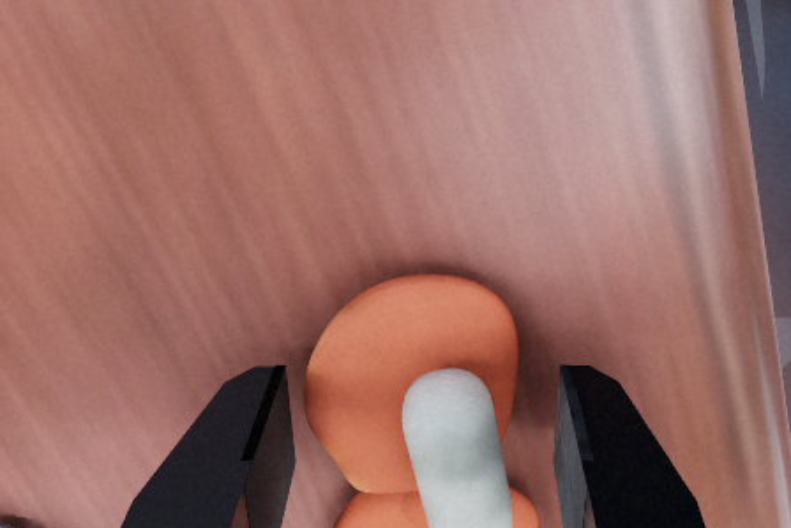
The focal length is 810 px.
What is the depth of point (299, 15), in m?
0.130
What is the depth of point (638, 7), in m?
0.129
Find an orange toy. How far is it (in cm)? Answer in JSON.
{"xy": [444, 405], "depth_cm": 13.5}
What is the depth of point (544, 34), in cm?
13.1
